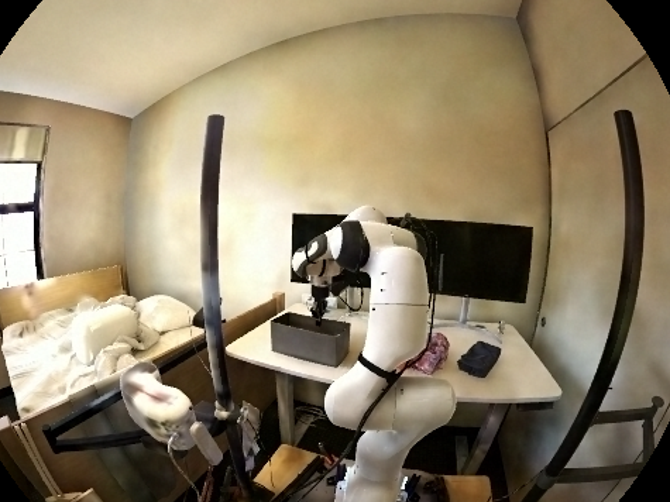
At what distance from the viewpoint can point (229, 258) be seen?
5.979 feet

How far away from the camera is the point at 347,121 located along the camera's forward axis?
4.783 feet

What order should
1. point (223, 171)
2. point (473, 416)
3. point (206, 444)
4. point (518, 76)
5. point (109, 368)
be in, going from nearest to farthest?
point (206, 444)
point (109, 368)
point (518, 76)
point (473, 416)
point (223, 171)

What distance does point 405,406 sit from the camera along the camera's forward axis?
38.7cm

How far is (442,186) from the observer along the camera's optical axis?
1.341 metres

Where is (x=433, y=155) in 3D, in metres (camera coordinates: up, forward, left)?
(0.530, 1.334, -0.552)

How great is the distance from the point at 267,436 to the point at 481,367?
148.1cm

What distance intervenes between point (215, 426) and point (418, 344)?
0.413 m

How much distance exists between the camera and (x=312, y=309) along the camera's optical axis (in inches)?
39.12

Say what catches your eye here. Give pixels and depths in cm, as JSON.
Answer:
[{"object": "dark blue folded cloth", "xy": [478, 353], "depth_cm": 91.9}, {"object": "grey box", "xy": [329, 340], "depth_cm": 88.8}]

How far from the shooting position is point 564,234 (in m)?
0.996

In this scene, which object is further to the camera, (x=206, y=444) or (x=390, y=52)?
(x=390, y=52)

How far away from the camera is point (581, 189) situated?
818mm

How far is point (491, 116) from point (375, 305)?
1.417m

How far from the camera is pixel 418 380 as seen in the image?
43.0cm

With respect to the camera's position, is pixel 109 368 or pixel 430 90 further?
pixel 430 90

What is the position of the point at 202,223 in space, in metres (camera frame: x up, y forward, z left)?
(0.045, 0.385, 0.213)

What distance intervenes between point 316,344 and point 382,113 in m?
1.292
